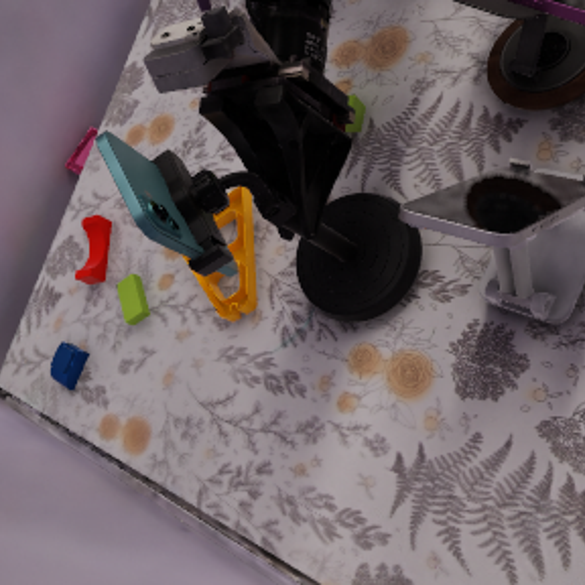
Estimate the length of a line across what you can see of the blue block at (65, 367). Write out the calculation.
True span ~ 4.6 cm
Edges: (59, 383), (75, 345)
Apparent span = sqrt((75 - 59)**2 + (383 - 345)**2) = 41 px
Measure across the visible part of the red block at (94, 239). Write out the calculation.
True span ~ 8.0 cm
Edges: (89, 284), (97, 215)
Apparent span = sqrt((97 - 89)**2 + (284 - 215)**2) = 69 px
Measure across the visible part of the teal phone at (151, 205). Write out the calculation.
True span ~ 7.8 cm
Edges: (111, 132), (177, 251)
Apparent span = sqrt((177 - 111)**2 + (251 - 132)**2) = 136 px
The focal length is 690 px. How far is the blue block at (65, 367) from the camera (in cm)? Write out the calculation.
Depth = focal length * true span / apparent span = 690 * 4.6 / 41 = 77.4 cm
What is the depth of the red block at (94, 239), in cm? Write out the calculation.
Depth = focal length * true span / apparent span = 690 * 8.0 / 69 = 80.0 cm
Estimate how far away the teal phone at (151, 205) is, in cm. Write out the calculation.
Depth = focal length * true span / apparent span = 690 * 7.8 / 136 = 39.6 cm
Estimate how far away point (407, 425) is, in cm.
53.7
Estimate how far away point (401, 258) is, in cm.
55.4
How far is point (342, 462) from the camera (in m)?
0.559
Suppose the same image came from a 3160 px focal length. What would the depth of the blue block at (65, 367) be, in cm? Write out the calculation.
Depth = focal length * true span / apparent span = 3160 * 4.6 / 41 = 354.5 cm
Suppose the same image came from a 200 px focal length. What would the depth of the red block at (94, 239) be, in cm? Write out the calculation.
Depth = focal length * true span / apparent span = 200 * 8.0 / 69 = 23.2 cm
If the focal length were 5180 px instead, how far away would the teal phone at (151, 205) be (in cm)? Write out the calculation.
Depth = focal length * true span / apparent span = 5180 * 7.8 / 136 = 297.1 cm
